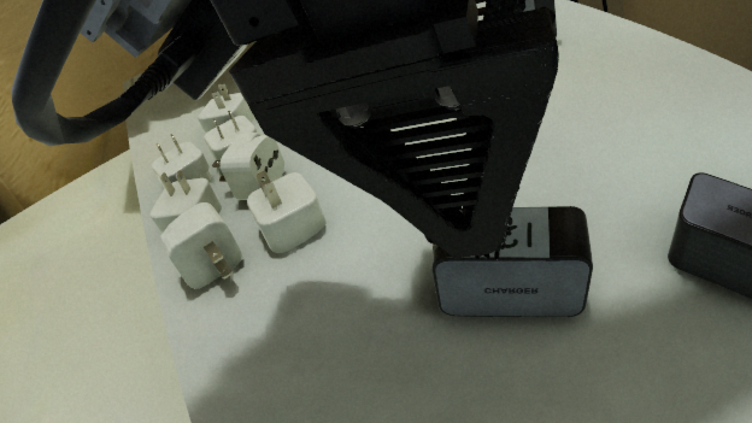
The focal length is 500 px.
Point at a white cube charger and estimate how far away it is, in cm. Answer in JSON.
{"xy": [277, 206], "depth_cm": 27.7}
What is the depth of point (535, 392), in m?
0.178
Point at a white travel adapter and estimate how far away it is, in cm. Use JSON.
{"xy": [210, 242], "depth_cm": 26.9}
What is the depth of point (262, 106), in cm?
10.7
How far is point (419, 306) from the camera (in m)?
0.228
